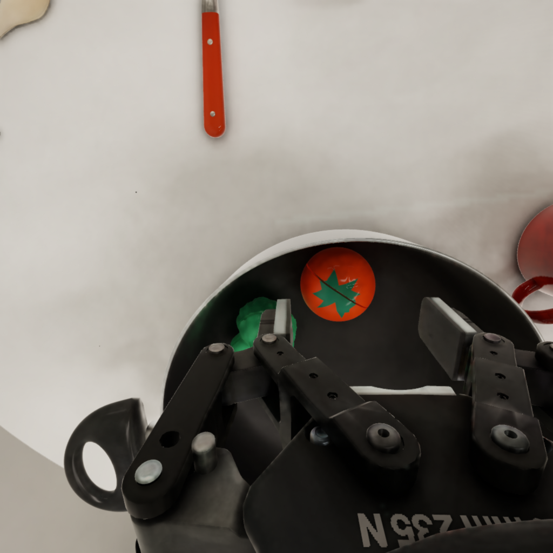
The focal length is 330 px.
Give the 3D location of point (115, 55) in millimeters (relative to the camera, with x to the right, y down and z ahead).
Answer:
(-130, -178, 265)

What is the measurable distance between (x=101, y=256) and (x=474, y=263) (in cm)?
33.1

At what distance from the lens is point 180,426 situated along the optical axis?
8.2cm

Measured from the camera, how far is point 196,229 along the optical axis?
0.291 m

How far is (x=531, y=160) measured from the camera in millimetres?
258

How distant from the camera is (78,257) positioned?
30.6cm

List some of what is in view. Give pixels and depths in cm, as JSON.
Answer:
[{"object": "orange toy tomato", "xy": [337, 292], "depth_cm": 24.4}, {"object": "red handled spoon", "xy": [213, 79], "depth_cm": 25.3}]

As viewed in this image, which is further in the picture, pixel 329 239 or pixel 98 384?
pixel 98 384

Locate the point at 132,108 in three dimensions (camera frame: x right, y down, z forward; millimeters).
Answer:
(-120, -140, 273)

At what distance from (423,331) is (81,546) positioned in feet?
2.772

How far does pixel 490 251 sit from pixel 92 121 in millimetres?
353

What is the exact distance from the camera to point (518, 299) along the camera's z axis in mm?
258

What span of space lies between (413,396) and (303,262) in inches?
7.76

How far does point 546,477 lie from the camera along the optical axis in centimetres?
6.9

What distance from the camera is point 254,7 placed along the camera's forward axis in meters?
0.249

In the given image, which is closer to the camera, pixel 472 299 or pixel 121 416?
pixel 121 416

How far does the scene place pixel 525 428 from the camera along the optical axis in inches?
2.74

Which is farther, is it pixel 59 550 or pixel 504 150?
pixel 59 550
